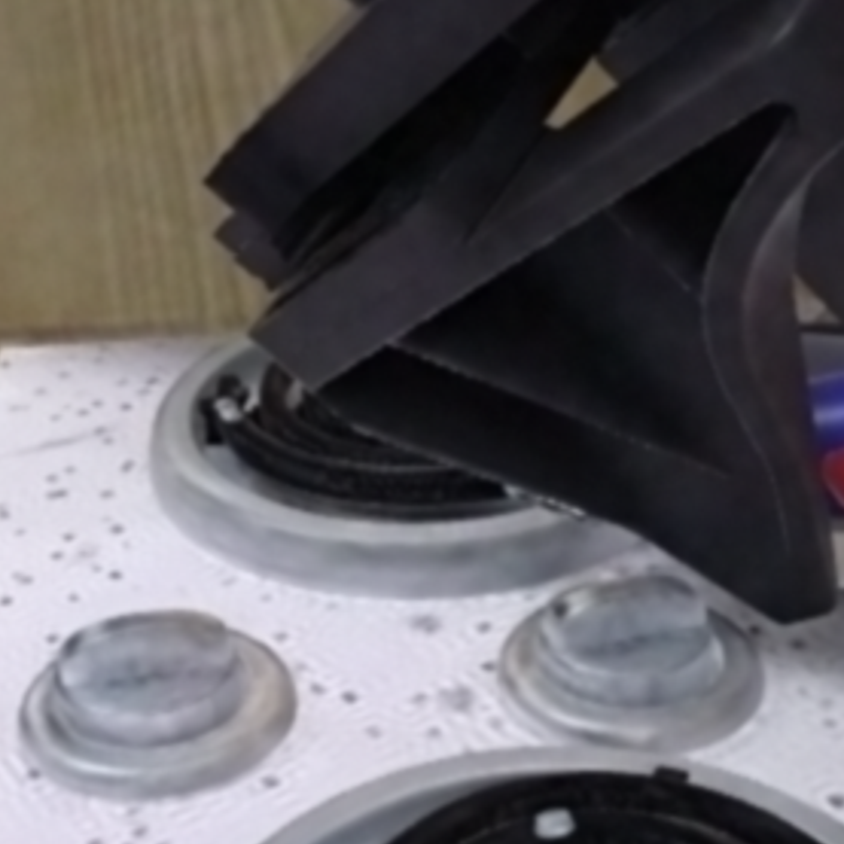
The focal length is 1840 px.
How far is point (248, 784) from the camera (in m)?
0.34
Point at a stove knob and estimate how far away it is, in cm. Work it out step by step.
Location: (144, 702)
Edge pixels: (55, 677), (239, 677)
Size in pixels = 239 - 55 = 184 px
Real size ≈ 3.5 cm
Distance from the camera = focal length × real size / size in pixels = 1840 × 3.5 / 184 = 35.0 cm
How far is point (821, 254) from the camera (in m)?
0.27
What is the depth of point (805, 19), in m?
0.15
